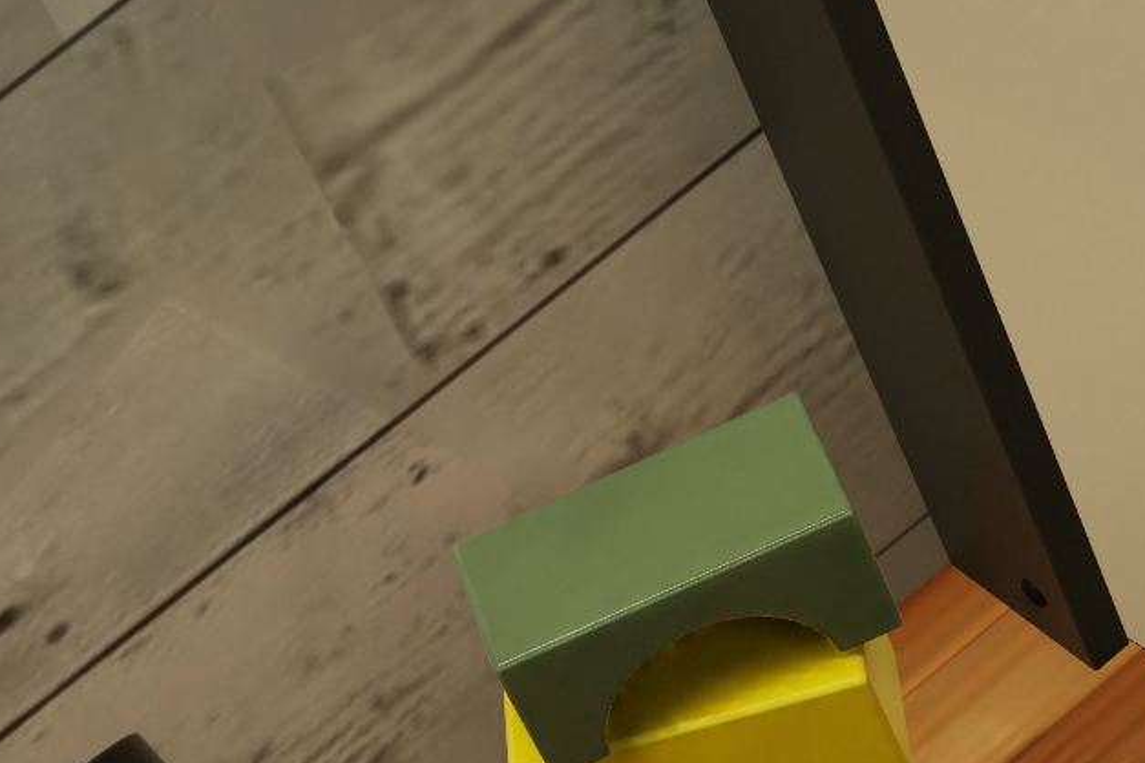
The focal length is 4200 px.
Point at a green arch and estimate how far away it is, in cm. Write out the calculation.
Position in the image: (745, 504)
Opposite edges: (493, 668), (852, 506)
Apparent size = sqrt((852 - 493)^2 + (668 - 506)^2) = 394 px
Physical size ≈ 6.0 cm
Depth = focal length * physical size / apparent size = 4200 * 6.0 / 394 = 64.0 cm
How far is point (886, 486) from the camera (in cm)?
80.6
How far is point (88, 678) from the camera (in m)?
0.719
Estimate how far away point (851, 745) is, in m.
0.669
